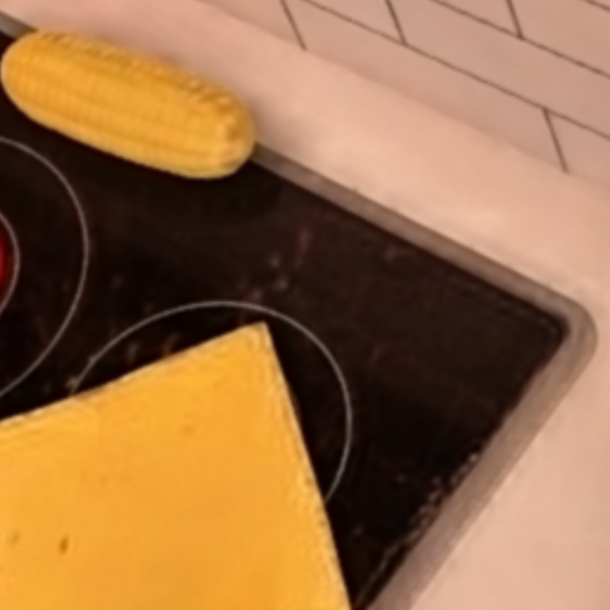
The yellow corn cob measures 0.03 meters across.
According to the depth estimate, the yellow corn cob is 0.86 meters from the camera.
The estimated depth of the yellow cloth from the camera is 0.81 meters.
